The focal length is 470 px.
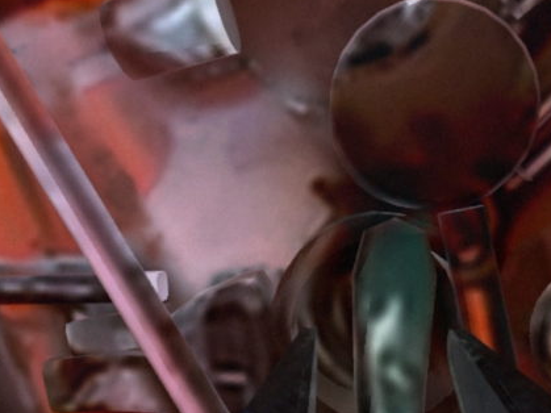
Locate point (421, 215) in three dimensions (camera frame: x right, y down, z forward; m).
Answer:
(0.037, 0.002, 0.115)

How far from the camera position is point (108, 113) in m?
0.124

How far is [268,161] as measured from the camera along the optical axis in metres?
0.119

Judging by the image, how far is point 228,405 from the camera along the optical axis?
100 mm

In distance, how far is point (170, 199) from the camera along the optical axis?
0.123 meters

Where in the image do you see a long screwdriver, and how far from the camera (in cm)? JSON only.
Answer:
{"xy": [74, 205], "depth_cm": 8.6}

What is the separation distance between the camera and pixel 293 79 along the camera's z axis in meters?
0.118

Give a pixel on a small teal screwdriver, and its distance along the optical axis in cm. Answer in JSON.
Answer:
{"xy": [408, 288], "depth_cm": 7.5}

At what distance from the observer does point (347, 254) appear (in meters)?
0.113

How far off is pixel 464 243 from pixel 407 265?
0.023 metres

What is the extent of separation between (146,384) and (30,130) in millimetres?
62

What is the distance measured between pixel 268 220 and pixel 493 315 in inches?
2.26

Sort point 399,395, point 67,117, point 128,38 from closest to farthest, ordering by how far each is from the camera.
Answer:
point 399,395
point 128,38
point 67,117

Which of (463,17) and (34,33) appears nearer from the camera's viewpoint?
(463,17)

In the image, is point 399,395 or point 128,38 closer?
point 399,395

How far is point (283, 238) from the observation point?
11.9cm

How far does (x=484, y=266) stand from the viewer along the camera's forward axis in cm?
9.0

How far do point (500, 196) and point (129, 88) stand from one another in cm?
9.7

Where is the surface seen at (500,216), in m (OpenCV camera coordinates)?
(0.057, 0.002, 0.113)
